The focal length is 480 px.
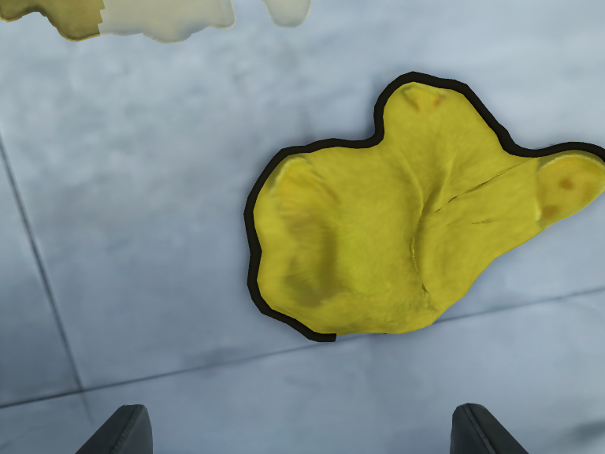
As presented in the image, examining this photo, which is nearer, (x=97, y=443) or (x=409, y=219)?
(x=97, y=443)

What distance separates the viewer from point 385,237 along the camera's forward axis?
1.048 feet

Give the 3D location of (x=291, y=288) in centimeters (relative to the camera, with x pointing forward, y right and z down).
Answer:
(33.3, -0.8, 4.2)

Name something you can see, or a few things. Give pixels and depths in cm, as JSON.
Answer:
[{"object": "yellow cloth", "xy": [367, 215], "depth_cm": 31.9}]

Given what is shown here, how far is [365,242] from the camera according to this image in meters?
0.316

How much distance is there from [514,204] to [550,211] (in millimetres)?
25

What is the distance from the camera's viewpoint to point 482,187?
315mm

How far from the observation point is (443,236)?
32.8cm

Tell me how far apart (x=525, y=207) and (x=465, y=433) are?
0.875 feet

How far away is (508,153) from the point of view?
321mm

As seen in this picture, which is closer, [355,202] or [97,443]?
[97,443]

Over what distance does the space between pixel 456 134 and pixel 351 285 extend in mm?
122

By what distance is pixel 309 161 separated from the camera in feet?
1.066

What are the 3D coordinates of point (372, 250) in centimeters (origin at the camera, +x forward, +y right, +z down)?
(31.3, 4.5, 1.5)

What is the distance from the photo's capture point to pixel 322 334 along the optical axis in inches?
13.67

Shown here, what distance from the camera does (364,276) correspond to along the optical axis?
318mm

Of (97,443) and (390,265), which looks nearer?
(97,443)

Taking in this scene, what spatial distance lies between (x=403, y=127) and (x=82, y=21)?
225mm
